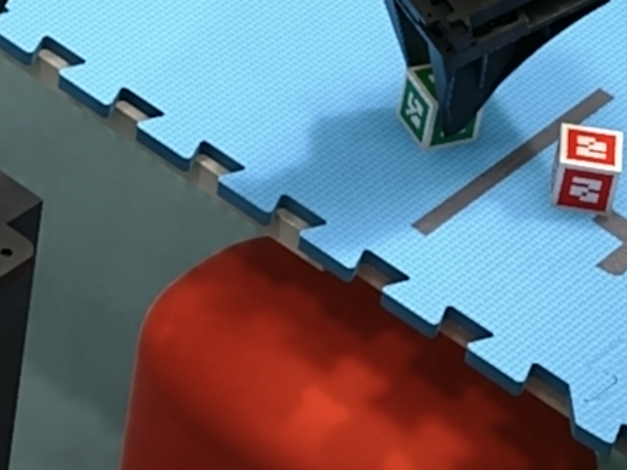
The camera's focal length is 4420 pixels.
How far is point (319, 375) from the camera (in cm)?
234.7
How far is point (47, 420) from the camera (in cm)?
290.2
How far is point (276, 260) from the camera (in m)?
2.419
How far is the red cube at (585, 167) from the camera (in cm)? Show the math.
Real span ≈ 4.5 cm
Edges: (579, 212), (592, 128)
Span in pixels = √((592 − 579)² + (212 − 128)²) = 85 px
Depth = focal length × real span ÷ span in pixels = 4420 × 4.5 ÷ 85 = 234.0 cm
